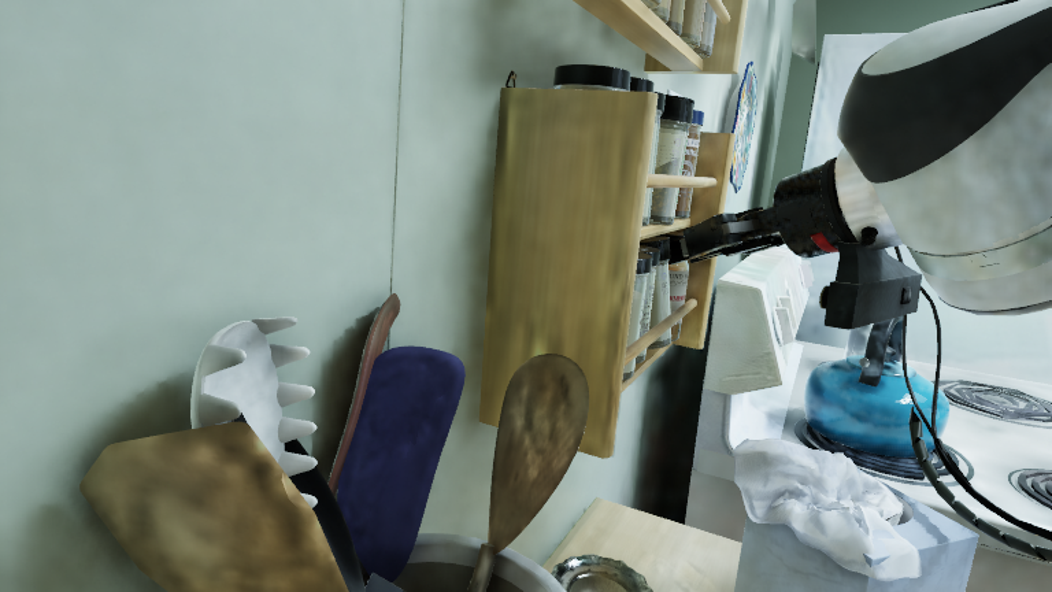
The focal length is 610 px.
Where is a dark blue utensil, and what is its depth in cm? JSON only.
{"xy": [392, 509], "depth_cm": 31.1}
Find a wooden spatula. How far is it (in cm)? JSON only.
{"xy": [192, 513], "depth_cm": 18.9}
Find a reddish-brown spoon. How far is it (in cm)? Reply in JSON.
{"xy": [380, 325], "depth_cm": 30.6}
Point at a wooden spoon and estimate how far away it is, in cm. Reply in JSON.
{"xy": [539, 396], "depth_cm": 32.2}
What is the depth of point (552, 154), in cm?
38.1
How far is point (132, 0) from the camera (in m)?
0.189
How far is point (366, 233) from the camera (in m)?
0.301
